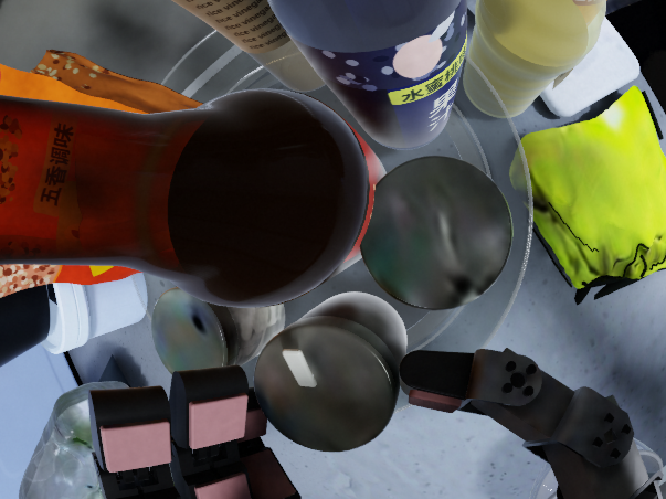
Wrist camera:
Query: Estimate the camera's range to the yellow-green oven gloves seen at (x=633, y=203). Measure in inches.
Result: Around 6.2 inches
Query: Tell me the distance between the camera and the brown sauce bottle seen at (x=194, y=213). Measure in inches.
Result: Around 2.9 inches
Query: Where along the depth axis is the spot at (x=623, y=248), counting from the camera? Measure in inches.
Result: Around 6.5 inches
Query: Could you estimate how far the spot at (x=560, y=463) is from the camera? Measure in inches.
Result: Around 3.4 inches
